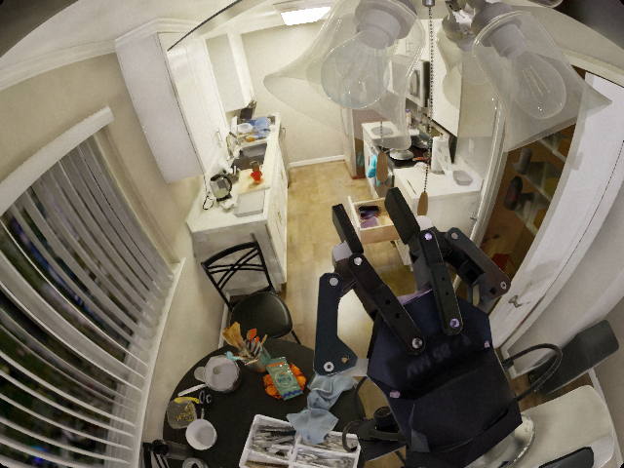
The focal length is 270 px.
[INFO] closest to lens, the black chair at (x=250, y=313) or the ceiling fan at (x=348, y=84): ceiling fan
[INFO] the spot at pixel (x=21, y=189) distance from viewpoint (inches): 20
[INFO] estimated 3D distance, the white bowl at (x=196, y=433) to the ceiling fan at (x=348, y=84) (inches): 59
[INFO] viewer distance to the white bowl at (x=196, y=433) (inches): 39
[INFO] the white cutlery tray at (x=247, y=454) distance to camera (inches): 36
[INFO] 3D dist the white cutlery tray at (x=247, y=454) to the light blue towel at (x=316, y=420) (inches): 15
